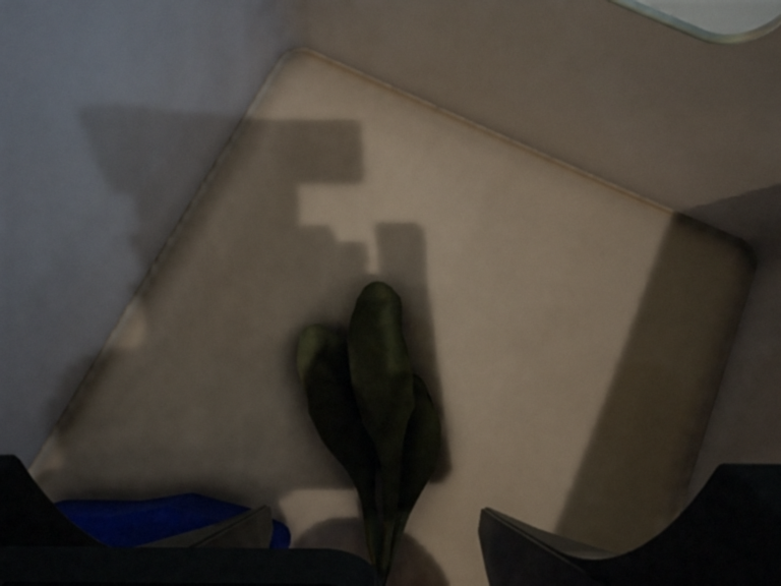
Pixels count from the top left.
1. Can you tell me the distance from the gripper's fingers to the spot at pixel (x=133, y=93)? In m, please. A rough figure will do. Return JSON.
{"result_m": 0.17}
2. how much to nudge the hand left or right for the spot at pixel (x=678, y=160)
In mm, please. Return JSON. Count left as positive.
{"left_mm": -134}
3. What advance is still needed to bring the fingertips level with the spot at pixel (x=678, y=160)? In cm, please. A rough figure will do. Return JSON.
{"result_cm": 10}
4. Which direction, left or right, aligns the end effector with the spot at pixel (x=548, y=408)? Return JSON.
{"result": "right"}
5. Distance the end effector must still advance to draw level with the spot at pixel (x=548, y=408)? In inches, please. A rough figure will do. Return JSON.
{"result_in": 3}
